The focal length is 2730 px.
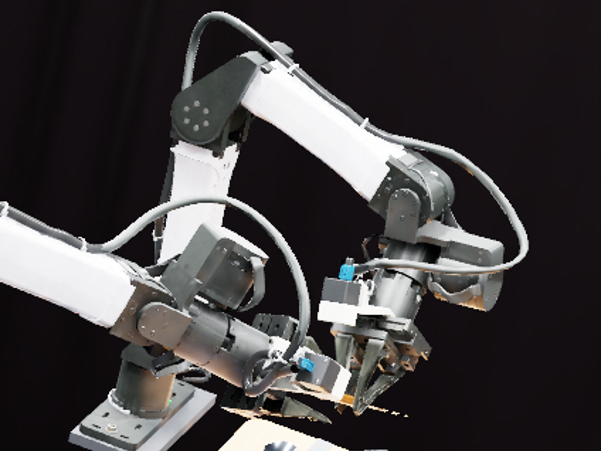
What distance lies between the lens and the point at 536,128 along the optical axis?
13.069ft

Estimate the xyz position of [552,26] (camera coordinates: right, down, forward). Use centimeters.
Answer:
(36.2, -28.7, 392.5)

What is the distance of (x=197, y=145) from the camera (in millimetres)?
2960

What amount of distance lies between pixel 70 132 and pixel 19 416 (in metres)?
0.484

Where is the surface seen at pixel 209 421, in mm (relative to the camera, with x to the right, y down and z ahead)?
(-142, 306, 4259)

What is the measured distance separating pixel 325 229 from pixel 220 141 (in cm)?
116.8

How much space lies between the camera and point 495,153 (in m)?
3.992

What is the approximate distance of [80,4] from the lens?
13.455ft

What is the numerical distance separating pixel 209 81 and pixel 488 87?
110.8 cm

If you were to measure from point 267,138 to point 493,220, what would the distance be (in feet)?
1.200

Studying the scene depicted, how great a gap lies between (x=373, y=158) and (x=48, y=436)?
158.6 centimetres

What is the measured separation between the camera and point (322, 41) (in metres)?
4.037

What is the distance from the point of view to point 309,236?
161.87 inches

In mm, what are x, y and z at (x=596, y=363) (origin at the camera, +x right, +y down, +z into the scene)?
(443, 207, 4087)

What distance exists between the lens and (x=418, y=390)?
4.141 meters

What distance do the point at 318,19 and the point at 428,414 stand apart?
2.060 ft

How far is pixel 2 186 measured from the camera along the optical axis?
13.965 feet

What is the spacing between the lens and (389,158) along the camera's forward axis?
9.436 ft
